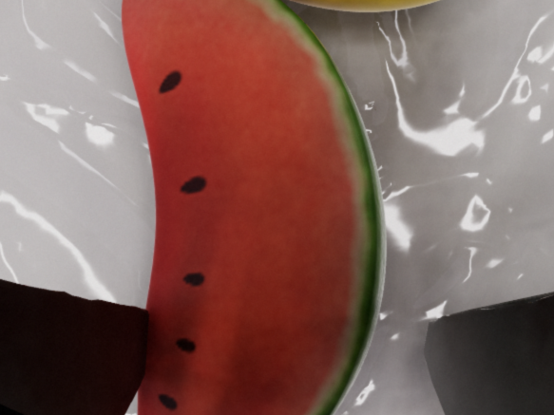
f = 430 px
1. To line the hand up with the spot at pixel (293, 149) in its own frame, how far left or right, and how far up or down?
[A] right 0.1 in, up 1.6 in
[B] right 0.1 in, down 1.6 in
A
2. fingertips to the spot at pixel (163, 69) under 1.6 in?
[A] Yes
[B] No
B
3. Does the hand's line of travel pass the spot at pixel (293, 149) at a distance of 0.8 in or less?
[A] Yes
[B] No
B
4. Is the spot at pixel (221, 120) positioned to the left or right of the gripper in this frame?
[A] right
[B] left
B
